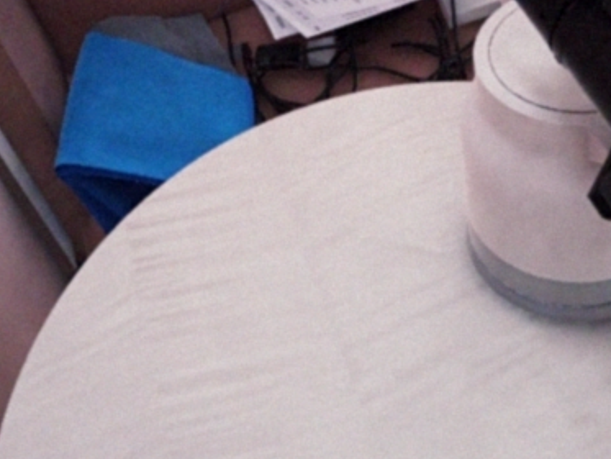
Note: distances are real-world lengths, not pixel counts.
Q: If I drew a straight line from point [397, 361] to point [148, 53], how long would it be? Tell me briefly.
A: 725 millimeters
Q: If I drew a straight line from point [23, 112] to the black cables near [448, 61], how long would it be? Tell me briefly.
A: 573 millimeters
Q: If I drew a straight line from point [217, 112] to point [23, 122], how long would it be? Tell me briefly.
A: 249 millimeters
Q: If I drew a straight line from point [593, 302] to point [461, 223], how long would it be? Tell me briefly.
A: 121 millimeters
